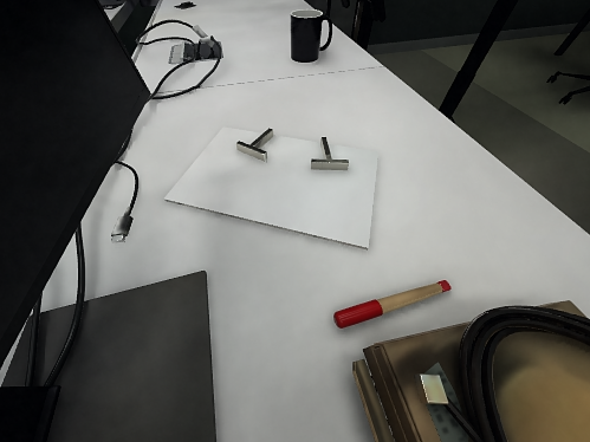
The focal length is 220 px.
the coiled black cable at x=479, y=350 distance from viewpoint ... 6.5 in
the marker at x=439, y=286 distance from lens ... 9.7 in
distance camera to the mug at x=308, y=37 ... 23.0 in
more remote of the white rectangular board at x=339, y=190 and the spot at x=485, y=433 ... the white rectangular board at x=339, y=190
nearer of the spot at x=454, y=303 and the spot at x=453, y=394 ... the spot at x=453, y=394
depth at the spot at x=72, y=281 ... 9.9 in
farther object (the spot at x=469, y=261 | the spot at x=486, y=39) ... the spot at x=486, y=39
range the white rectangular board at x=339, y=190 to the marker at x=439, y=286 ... 6.7 in
